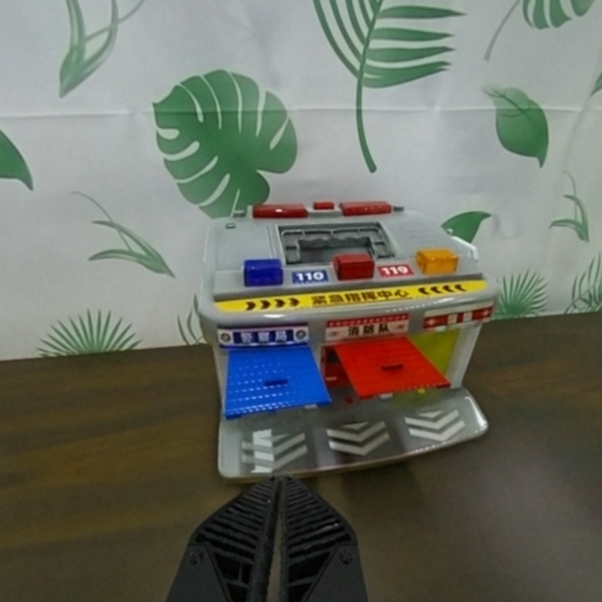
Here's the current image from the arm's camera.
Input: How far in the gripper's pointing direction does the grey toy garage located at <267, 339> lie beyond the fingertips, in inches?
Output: About 1.8in.
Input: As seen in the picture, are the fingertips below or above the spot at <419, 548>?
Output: Above.
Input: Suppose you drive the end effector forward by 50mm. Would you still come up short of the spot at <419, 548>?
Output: Nope.
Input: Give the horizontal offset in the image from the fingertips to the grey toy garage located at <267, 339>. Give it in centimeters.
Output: Left by 1.2cm.
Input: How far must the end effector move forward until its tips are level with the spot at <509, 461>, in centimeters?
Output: About 8.7cm.
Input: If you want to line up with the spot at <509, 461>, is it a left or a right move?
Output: Right.
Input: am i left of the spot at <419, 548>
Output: Yep.
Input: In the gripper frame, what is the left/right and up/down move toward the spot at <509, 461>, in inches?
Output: Right by 7.1in, down by 1.8in.
